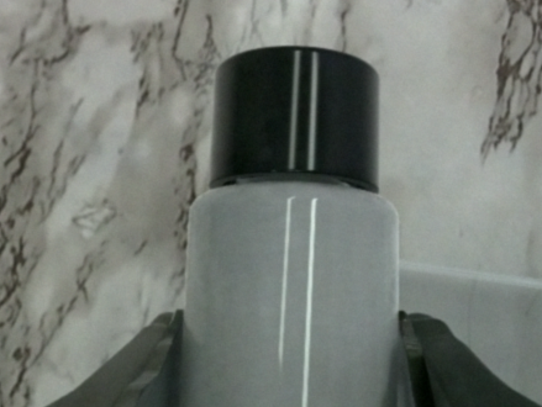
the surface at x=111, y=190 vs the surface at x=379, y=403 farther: The surface at x=111, y=190.
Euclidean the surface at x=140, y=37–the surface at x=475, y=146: 0.104 m.
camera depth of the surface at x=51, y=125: 0.246 m.
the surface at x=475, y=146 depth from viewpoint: 0.262 m.
